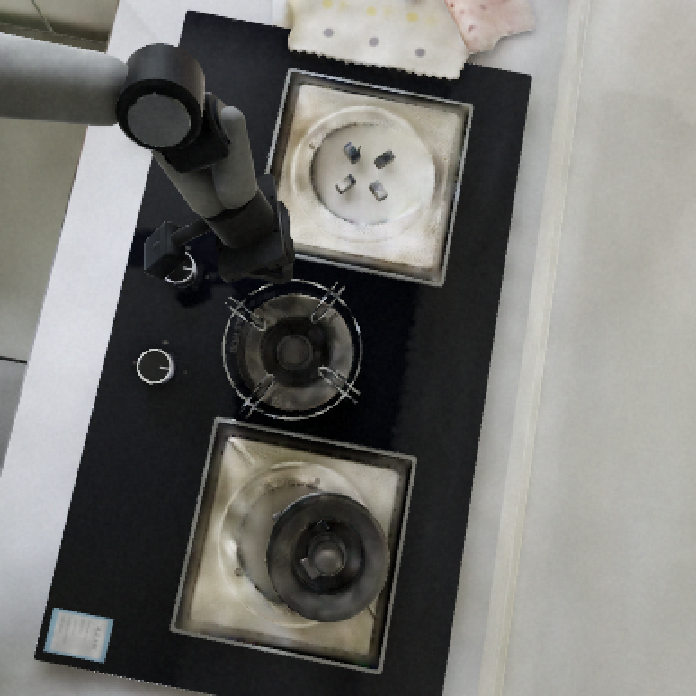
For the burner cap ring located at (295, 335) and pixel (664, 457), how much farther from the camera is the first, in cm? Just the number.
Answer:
23.2
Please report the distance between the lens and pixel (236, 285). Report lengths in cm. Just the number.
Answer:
75.7
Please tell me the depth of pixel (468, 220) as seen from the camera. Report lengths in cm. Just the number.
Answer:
79.1
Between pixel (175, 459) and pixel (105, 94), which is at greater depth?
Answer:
pixel (175, 459)
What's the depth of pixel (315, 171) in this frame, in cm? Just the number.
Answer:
76.9
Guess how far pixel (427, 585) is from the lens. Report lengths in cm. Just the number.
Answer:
75.6
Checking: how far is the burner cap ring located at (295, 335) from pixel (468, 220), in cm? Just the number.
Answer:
24.6
